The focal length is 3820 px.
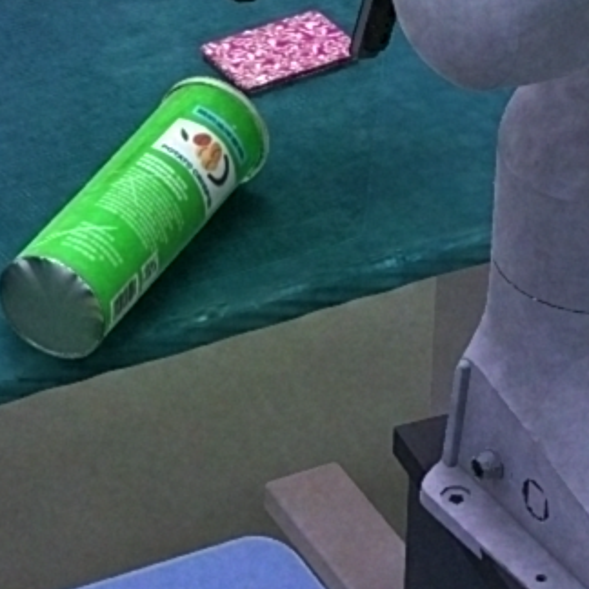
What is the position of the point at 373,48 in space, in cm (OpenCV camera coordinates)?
(4.5, -13.9, 215.9)

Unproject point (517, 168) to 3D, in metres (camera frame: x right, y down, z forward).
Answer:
(0.112, -0.064, 1.931)

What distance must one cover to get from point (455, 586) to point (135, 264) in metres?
0.258

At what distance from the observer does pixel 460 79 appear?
72.01 inches

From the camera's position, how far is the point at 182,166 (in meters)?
2.212

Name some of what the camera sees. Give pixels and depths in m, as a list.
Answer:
- green chips can (35, 291): 2.145 m
- pink patterned rectangle (306, 29): 2.441 m

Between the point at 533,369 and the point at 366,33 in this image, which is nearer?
the point at 533,369

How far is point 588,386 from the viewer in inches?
77.17

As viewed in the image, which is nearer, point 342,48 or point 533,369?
point 533,369

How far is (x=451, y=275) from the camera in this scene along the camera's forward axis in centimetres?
280.6

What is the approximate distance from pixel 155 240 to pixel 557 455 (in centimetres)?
32.3

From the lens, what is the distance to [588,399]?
1.959 metres

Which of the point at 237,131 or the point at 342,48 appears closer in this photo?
the point at 237,131

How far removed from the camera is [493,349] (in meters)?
1.998

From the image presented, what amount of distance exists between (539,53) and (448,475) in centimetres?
32.2

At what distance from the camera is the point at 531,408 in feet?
6.478

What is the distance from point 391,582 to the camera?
312.0cm

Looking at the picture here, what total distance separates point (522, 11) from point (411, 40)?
0.069 metres
